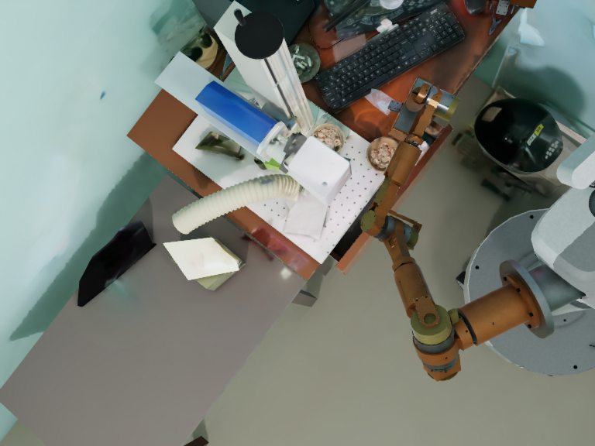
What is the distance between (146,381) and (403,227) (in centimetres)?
86.3

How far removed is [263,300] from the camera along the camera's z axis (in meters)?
1.881

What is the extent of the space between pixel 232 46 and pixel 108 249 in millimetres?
789

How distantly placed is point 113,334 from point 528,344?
1.305 m

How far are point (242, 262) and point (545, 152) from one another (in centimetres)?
110.7

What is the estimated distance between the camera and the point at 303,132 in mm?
1869

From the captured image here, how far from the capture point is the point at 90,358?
1930mm

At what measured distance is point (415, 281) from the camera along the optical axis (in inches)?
58.08

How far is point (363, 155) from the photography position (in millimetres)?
1884

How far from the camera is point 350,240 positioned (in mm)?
2015

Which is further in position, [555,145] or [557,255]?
[555,145]

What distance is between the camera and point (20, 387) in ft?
6.388

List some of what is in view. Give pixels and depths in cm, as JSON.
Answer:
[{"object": "black helmet", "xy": [522, 132], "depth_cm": 220.0}, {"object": "black keyboard", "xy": [345, 83], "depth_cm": 192.2}, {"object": "ribbed hose", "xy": [256, 190], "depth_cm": 175.0}, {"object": "papers", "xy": [206, 251], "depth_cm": 183.0}]

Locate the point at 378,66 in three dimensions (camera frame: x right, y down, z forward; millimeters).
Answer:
(234, -451, 1915)

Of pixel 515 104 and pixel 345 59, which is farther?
pixel 515 104

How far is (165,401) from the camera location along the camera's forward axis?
187.8 cm

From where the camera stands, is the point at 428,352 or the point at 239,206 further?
the point at 239,206

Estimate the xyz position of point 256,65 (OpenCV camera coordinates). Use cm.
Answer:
(-8.5, -32.9, 138.6)
